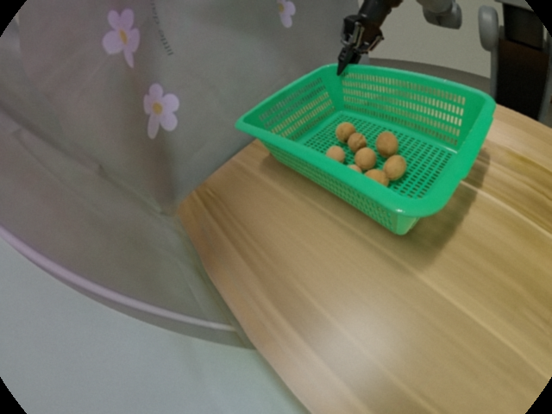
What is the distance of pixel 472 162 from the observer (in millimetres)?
138

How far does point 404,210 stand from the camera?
0.14 meters

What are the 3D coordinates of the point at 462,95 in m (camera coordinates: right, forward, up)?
(0.259, 0.205, 0.155)

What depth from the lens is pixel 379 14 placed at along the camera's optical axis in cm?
25.0

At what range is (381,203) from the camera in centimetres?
15.5

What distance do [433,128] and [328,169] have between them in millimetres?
238

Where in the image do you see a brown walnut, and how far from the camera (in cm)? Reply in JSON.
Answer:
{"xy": [393, 167], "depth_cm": 26.3}

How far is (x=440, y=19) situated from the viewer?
0.35 m

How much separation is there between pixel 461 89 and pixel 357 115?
0.23 meters

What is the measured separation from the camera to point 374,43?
31.7cm

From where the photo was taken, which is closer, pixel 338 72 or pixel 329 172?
pixel 329 172

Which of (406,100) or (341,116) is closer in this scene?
(406,100)

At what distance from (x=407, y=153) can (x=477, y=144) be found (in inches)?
6.28

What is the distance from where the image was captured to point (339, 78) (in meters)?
0.39

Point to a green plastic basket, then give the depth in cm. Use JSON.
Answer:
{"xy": [477, 122], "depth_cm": 15.7}

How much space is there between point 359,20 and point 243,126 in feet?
0.90

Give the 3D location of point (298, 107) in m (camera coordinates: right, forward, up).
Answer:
(0.044, 0.396, 0.190)

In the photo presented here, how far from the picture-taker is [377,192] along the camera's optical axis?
0.16 metres

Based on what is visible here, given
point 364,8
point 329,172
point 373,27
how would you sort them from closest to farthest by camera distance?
point 329,172 → point 364,8 → point 373,27
